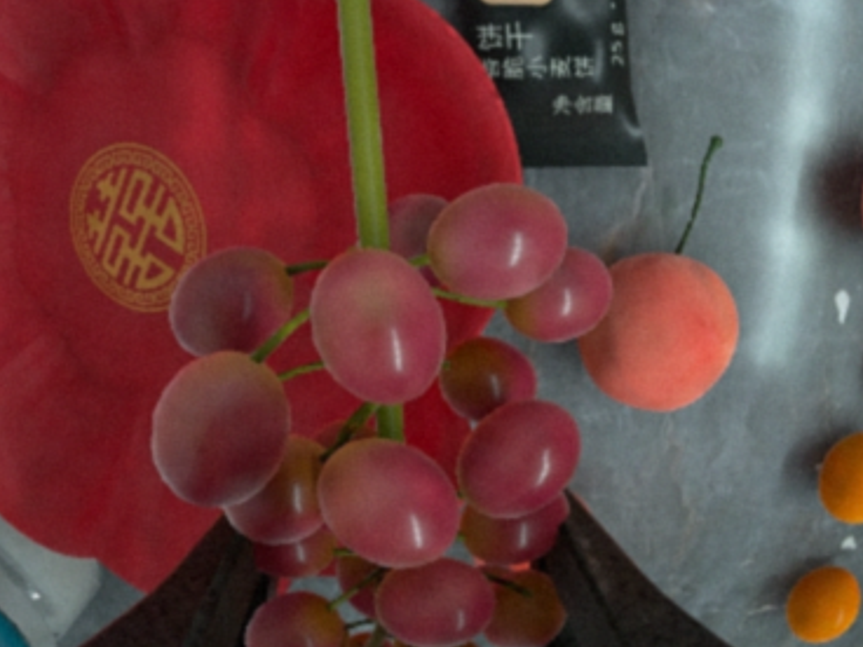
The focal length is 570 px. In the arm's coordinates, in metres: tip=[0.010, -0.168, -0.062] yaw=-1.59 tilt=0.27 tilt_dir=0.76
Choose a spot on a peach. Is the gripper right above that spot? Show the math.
Peach: at (690, 327)
Where the gripper would land: (434, 412)
Offset right in the picture: about 0.058 m
Offset up in the picture: about 0.023 m
Picture right, in the arm's axes = (cos(yaw), sin(yaw)) = (cos(-1.59), sin(-1.59)) = (-0.019, -1.000)
Picture up, in the arm's axes = (-sin(yaw), cos(yaw)) = (1.000, -0.019)
Move = offset right * picture right + offset up * picture up = 0.058 * (-0.019, -1.000) + 0.023 * (1.000, -0.019) = (0.022, -0.058) m
Goal = tip + move = (0.010, -0.168) + (0.022, -0.058) = (0.032, -0.226) m
Distance to move = sqrt(0.022^2 + (-0.058)^2) = 0.062 m
Lined up (within 0.02 m)? 0.062 >= 0.02, so no
